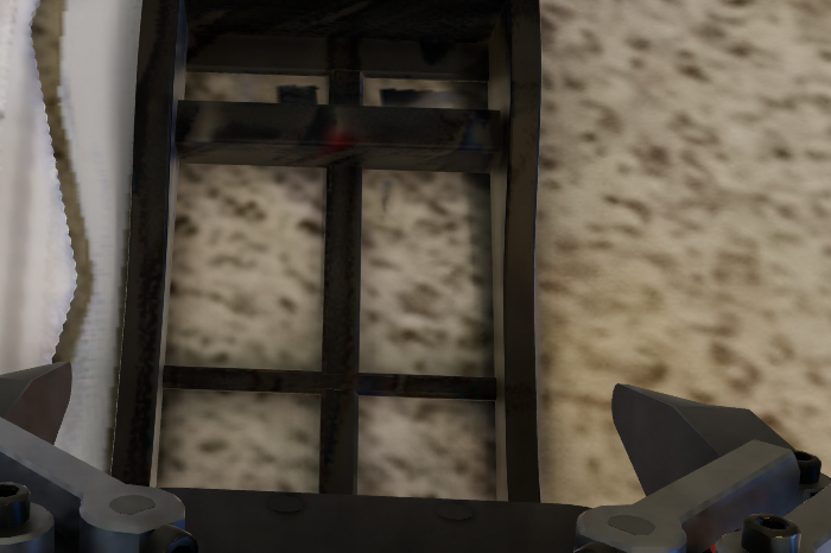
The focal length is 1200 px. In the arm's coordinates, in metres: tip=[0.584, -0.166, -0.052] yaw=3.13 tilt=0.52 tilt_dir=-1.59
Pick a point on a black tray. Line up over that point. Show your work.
Black tray: at (214, 26)
Going straight down, the gripper lands at: (333, 382)
Gap right in the image ≈ -0.030 m
Gap up in the image ≈ 0.082 m
Image right, in the arm's axes = (cos(yaw), sin(yaw)) = (cos(3.13), sin(3.13)) = (-1.000, 0.012)
Image up, in the arm's axes = (-sin(yaw), cos(yaw)) = (-0.012, -1.000)
Move = gap right × image right + gap up × image up = -0.030 × (-1.000, 0.012) + 0.082 × (-0.012, -1.000) = (0.029, -0.082) m
Goal = tip + move = (0.584, -0.166) + (0.029, -0.082) = (0.613, -0.248) m
Length of the move = √(0.029² + (-0.082)²) = 0.087 m
Already lined up (within 0.02 m)? 0.087 ≥ 0.02, so no
